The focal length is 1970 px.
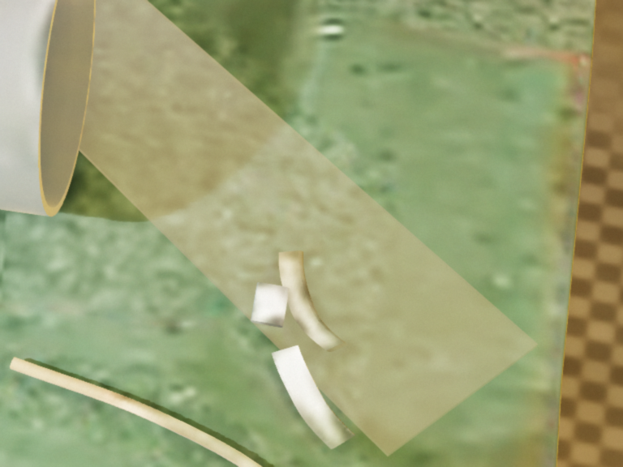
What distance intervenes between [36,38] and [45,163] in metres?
0.059

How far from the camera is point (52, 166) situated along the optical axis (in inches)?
18.55

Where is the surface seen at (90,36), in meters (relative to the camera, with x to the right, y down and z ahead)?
(-0.054, -0.048, 0.476)

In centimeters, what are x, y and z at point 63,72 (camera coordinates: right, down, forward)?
(-6.0, -3.9, 47.8)

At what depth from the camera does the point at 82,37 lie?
47.6cm

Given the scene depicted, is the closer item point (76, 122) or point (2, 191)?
point (2, 191)

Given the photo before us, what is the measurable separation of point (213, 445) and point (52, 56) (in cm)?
10.6

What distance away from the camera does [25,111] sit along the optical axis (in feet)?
1.378

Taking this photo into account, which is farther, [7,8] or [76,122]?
[76,122]

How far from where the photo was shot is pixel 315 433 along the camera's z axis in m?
0.446

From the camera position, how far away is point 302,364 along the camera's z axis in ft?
1.480

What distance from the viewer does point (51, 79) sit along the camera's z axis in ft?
1.570

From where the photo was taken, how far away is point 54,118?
47.7cm

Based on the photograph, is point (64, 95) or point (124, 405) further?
point (64, 95)

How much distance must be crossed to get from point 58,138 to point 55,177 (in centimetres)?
1.2

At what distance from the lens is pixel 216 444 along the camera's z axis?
441mm
